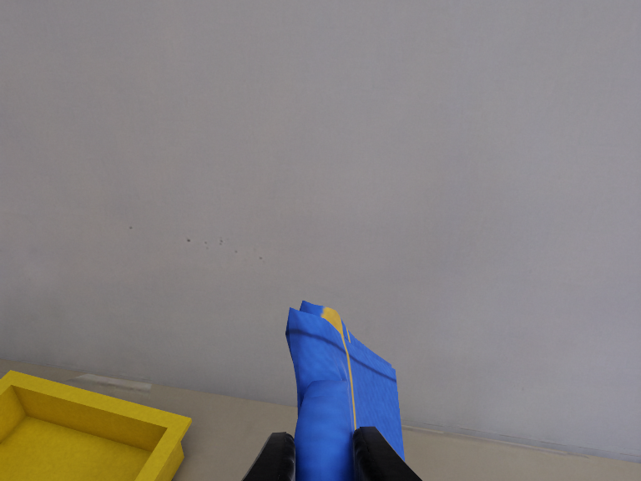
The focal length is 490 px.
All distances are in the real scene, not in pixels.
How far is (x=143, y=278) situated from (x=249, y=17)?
381 millimetres

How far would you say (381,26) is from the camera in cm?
45.3

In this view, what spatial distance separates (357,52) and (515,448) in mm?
580

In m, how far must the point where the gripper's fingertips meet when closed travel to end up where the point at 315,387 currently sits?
0.02

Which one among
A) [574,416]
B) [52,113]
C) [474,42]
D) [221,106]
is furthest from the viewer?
[574,416]

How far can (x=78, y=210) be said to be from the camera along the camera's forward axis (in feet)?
2.07

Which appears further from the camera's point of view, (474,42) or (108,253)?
(108,253)

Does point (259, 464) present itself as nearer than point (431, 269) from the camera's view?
Yes

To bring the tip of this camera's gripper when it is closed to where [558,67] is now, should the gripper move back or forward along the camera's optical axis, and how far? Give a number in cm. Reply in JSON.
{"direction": "forward", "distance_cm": 33.3}

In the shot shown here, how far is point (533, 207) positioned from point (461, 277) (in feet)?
0.39

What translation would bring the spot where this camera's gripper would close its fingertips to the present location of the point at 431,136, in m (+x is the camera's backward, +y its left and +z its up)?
(-0.388, -0.112, 0.158)

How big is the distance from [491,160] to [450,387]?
345 mm

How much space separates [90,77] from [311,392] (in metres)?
0.52

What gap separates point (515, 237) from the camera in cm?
54.7

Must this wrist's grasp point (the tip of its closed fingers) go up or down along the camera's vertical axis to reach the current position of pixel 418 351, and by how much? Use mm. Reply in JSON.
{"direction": "down", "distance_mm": 99}

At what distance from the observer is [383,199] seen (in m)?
0.55

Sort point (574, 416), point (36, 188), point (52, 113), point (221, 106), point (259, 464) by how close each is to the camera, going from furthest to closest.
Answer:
point (574, 416) > point (36, 188) > point (52, 113) > point (221, 106) > point (259, 464)

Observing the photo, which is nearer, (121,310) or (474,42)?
(474,42)

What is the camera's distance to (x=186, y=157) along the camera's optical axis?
563mm

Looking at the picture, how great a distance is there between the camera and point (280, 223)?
0.59m

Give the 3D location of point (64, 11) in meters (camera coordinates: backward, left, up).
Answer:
(-0.495, 0.257, 0.230)

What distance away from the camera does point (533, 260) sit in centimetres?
55.9

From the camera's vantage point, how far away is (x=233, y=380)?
0.76 metres

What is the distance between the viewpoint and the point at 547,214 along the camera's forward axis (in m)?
0.53

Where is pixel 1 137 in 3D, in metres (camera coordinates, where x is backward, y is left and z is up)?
(-0.591, 0.383, 0.124)

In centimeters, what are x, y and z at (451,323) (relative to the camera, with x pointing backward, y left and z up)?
(-62.9, -16.8, -10.6)

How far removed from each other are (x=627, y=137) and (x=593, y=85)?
64 mm
